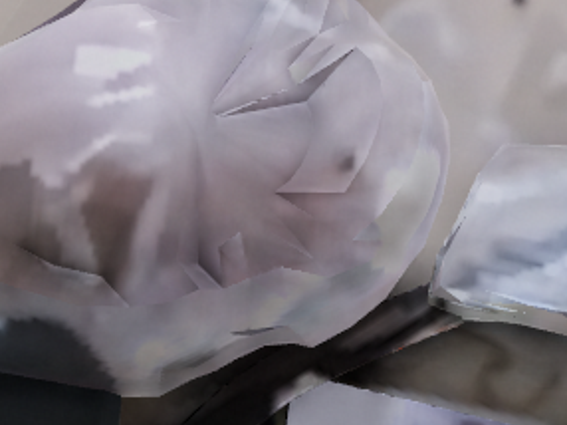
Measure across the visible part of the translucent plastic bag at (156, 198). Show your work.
True size: about 13.1 cm
Edges: (44, 22), (253, 349)
Size in the image = sqrt((253 - 44)^2 + (349 - 22)^2) = 388 px
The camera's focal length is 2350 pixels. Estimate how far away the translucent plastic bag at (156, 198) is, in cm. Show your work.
Depth = focal length * true size / size in the image = 2350 * 13.1 / 388 = 79.3 cm
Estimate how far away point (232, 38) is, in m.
0.79
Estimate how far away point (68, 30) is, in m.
0.78
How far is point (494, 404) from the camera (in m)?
0.84
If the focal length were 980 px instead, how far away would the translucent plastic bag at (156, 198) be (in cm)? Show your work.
Depth = focal length * true size / size in the image = 980 * 13.1 / 388 = 33.1 cm
